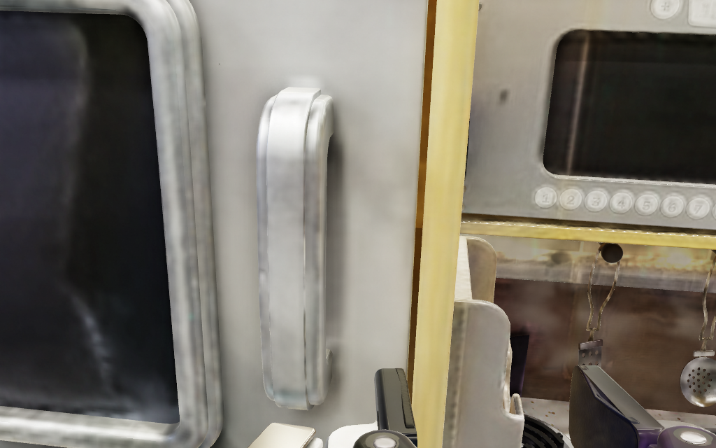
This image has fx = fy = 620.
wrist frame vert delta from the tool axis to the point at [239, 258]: Up by 25 mm
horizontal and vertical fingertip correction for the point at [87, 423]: Left by 138 mm; down by 43 mm
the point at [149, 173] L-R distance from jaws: Left by 103 mm
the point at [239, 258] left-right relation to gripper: Left
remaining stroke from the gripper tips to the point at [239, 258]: 53 mm
